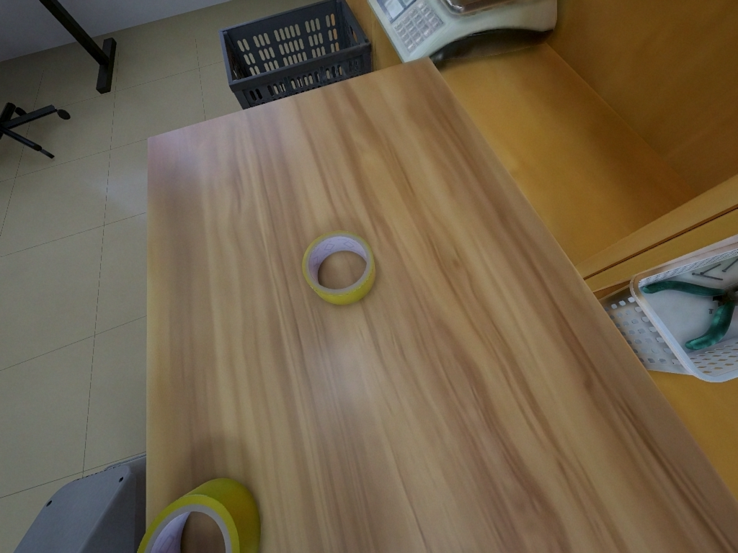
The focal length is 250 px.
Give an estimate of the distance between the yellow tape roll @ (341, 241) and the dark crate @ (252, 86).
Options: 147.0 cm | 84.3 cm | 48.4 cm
84.3 cm
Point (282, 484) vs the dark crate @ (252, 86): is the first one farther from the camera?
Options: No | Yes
No
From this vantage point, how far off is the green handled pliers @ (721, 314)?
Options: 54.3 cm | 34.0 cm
34.0 cm
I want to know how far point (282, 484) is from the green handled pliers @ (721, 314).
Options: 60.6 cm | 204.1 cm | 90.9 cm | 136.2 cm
60.6 cm
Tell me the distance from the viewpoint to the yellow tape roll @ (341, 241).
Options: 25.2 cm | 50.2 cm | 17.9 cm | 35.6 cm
35.6 cm
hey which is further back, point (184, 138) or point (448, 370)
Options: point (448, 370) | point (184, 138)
point (184, 138)
